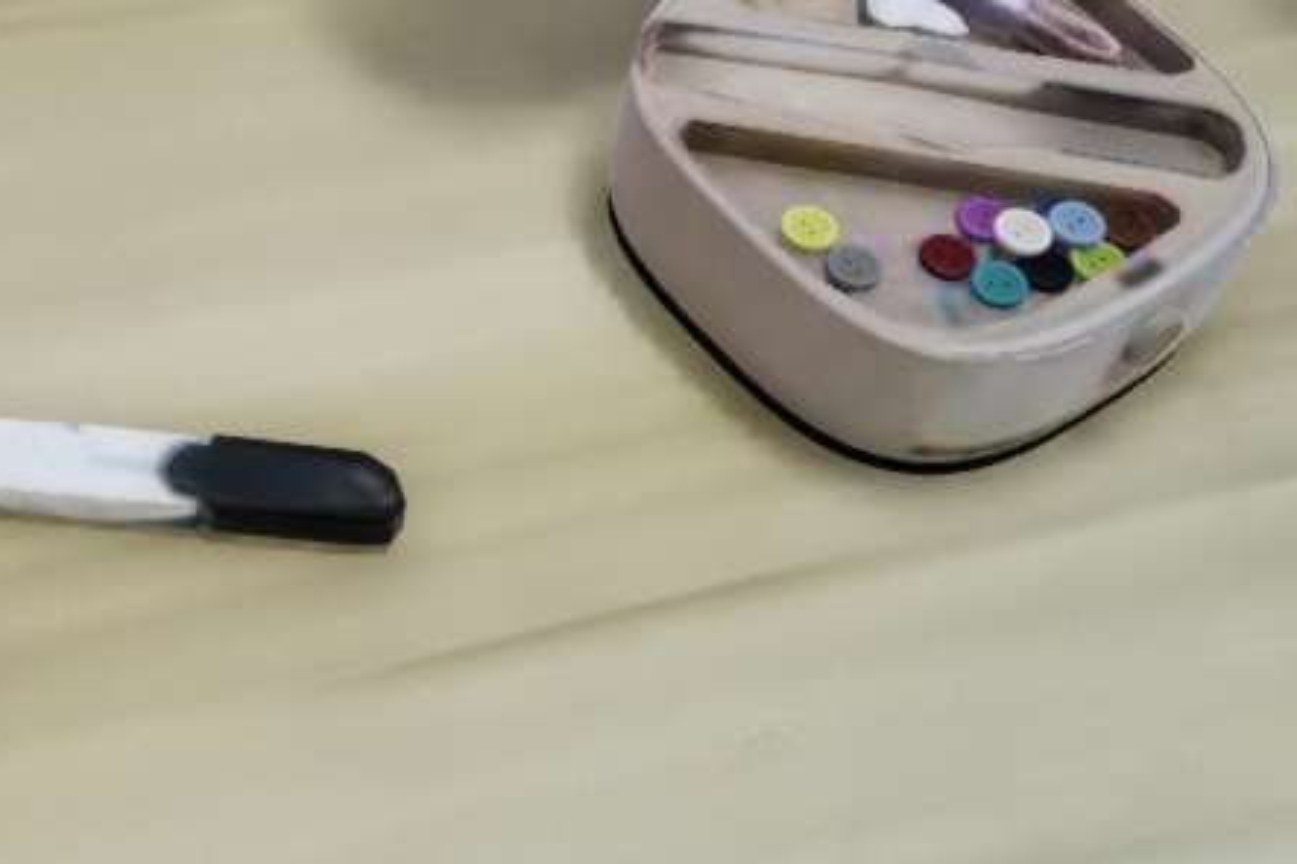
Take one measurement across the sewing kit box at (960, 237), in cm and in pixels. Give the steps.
Real size ≈ 12.4 cm
Edges: (615, 237), (1255, 237)
Size in pixels = 1255 − 615 = 640 px
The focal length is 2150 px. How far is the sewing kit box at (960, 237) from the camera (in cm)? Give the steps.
Depth = focal length × real size ÷ size in pixels = 2150 × 12.4 ÷ 640 = 41.7 cm
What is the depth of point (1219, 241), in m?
0.415
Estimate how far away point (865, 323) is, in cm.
39.7
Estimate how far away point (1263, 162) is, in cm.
42.9
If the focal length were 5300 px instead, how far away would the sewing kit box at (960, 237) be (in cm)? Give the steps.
Depth = focal length × real size ÷ size in pixels = 5300 × 12.4 ÷ 640 = 102.7 cm
